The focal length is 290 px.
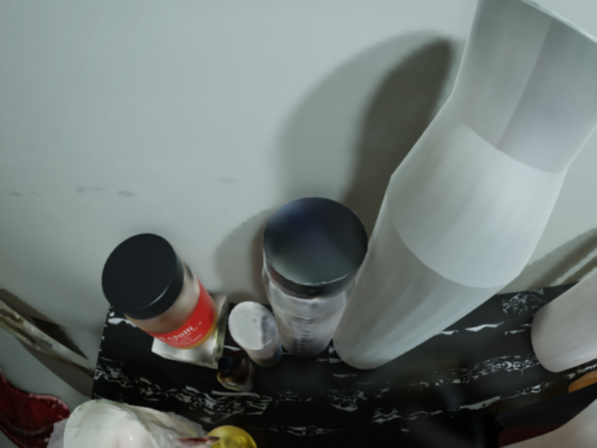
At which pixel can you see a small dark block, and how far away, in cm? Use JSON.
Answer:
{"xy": [236, 374], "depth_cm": 23.8}

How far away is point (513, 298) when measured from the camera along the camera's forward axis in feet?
1.041

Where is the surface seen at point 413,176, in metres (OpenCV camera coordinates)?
(0.042, -0.017, 0.099)

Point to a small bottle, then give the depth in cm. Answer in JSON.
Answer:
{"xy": [260, 331], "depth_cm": 19.7}

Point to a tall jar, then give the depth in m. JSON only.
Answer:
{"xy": [324, 257], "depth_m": 0.142}

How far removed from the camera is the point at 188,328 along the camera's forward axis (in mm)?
223

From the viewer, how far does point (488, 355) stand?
0.276 metres

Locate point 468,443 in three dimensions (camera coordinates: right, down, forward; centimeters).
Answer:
(19.0, 24.6, 21.6)

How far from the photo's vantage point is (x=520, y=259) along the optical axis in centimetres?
8.5

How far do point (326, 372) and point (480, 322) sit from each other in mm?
207

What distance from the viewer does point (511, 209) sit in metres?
0.072

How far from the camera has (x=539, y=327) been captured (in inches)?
10.67

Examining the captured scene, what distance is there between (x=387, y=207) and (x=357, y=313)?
0.097m

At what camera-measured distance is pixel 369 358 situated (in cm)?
22.9

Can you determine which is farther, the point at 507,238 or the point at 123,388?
the point at 123,388

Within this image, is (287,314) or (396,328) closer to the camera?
(396,328)

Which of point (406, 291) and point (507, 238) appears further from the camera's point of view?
point (406, 291)

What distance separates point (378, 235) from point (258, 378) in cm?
22.8

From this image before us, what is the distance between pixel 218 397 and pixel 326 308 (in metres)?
0.195

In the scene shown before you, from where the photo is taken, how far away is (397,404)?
0.254 metres
